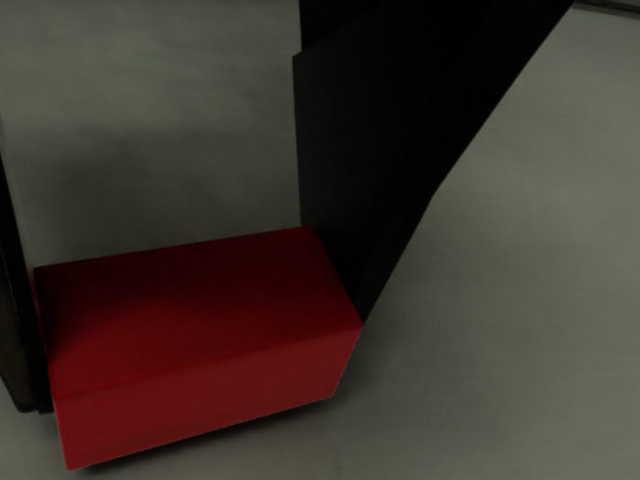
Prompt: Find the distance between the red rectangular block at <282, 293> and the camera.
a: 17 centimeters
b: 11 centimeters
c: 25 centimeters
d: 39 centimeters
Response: b: 11 centimeters

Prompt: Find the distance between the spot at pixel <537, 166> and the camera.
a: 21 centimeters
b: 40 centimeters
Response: a: 21 centimeters

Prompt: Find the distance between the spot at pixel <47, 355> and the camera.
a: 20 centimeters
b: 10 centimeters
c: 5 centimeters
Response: b: 10 centimeters

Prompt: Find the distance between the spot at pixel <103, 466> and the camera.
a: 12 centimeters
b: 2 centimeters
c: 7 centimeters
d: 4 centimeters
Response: a: 12 centimeters

